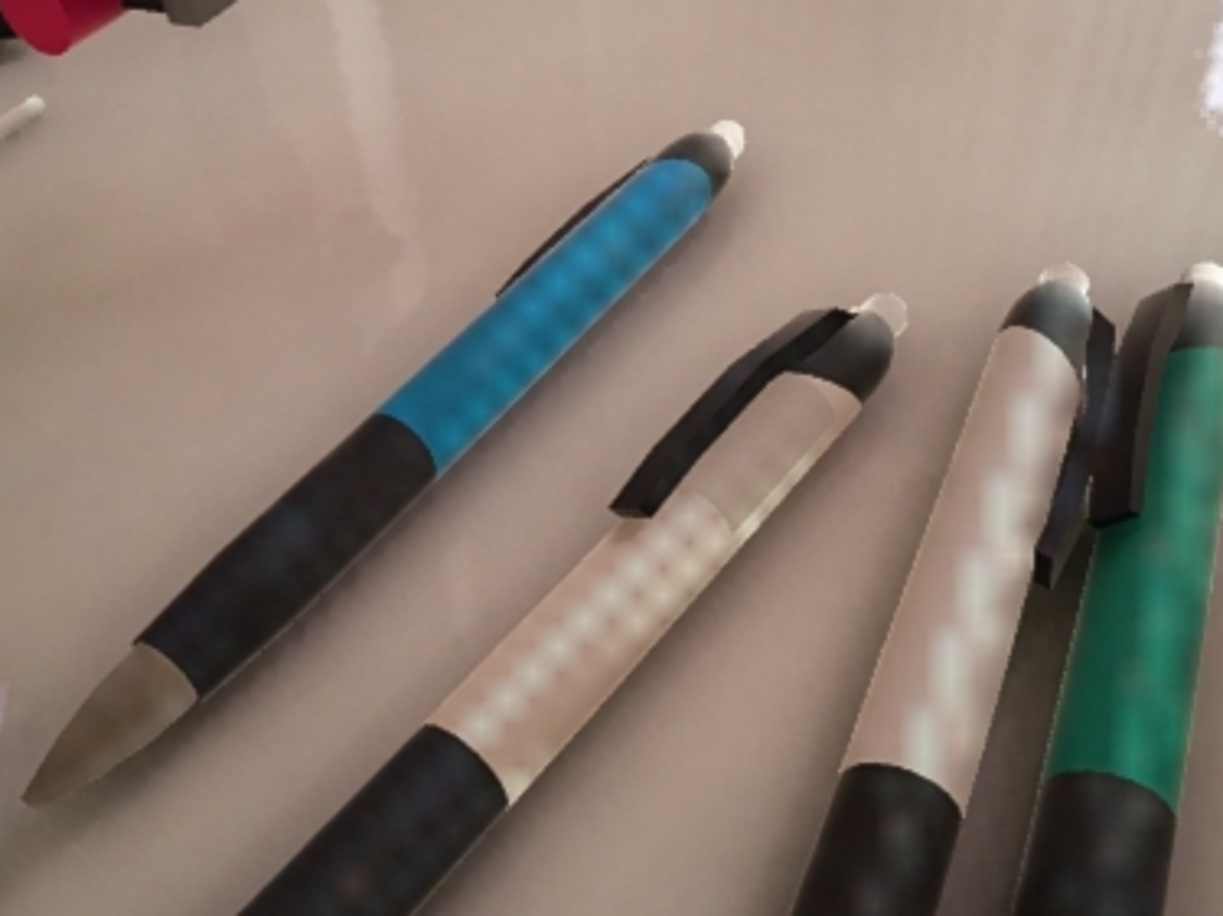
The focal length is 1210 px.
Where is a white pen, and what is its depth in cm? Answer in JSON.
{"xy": [781, 428], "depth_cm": 13.3}
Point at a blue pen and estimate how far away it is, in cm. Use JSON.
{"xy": [256, 598], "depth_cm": 12.3}
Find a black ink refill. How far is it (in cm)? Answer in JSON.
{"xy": [4, 122], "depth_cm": 21.9}
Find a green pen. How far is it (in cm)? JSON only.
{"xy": [1188, 330], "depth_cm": 13.8}
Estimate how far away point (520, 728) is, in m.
0.108
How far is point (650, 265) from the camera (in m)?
0.171
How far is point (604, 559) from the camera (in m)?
0.120
